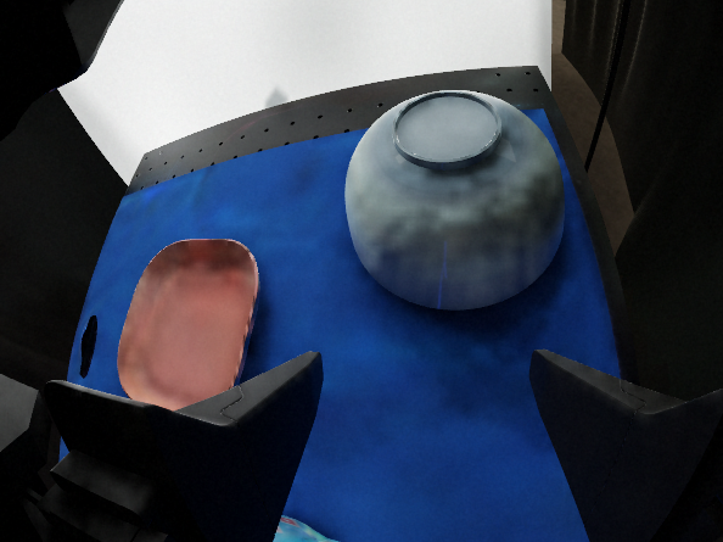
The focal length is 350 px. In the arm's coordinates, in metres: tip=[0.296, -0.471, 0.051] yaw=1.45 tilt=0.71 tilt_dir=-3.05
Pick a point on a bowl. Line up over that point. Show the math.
Bowl: at (469, 169)
Where the gripper would land: (445, 394)
Offset right in the picture ≈ 0.021 m
Offset up in the picture ≈ 0.094 m
Picture right, in the arm's axes = (cos(yaw), sin(yaw)) = (cos(1.45), sin(1.45)) = (0.121, 0.993)
Picture up, in the arm's axes = (-sin(yaw), cos(yaw)) = (-0.993, 0.121)
Move = offset right × picture right + offset up × picture up = 0.021 × (0.121, 0.993) + 0.094 × (-0.993, 0.121) = (-0.091, 0.032) m
Target = tip + move = (0.296, -0.471) + (-0.091, 0.032) = (0.205, -0.439) m
Distance to move = √((-0.091)² + 0.032²) = 0.096 m
Lined up already (within 0.02 m)? 0.096 ≥ 0.02, so no
